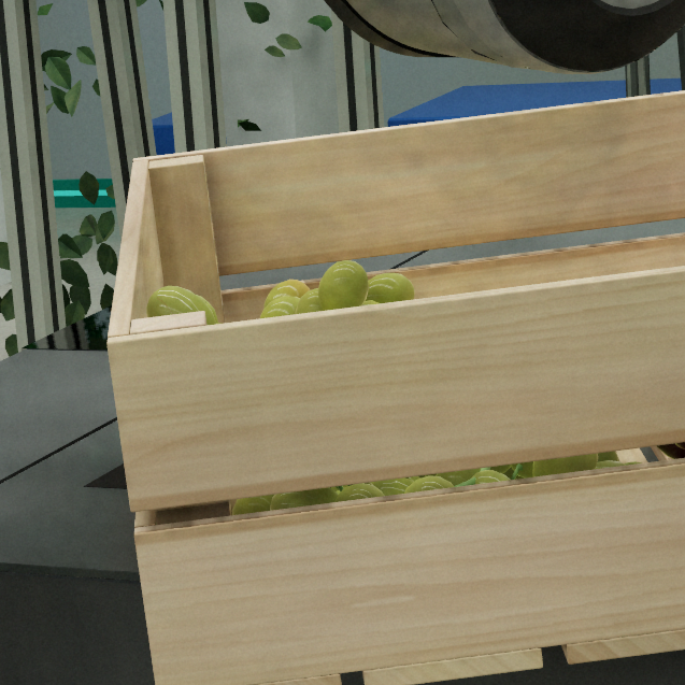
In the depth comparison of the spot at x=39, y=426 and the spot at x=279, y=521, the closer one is the spot at x=279, y=521.
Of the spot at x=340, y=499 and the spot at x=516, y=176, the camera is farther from the spot at x=516, y=176.
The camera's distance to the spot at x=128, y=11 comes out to 2.21 meters.
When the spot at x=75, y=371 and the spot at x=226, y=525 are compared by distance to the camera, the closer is the spot at x=226, y=525.
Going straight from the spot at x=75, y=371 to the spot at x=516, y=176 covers 0.30 meters.
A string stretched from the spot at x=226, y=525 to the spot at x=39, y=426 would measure 0.43 meters.
